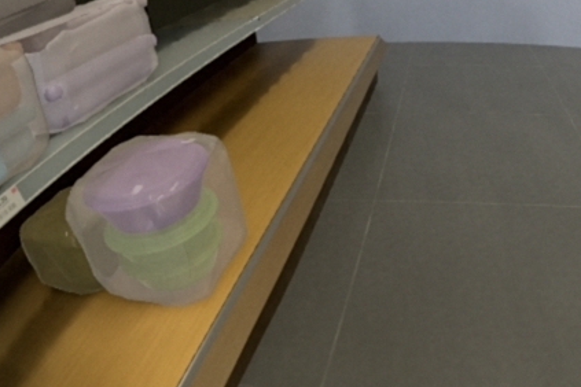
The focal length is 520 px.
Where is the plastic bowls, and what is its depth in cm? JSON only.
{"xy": [133, 212], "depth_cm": 61.9}
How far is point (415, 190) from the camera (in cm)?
125.3
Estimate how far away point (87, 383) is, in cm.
63.8
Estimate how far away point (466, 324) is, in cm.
85.6
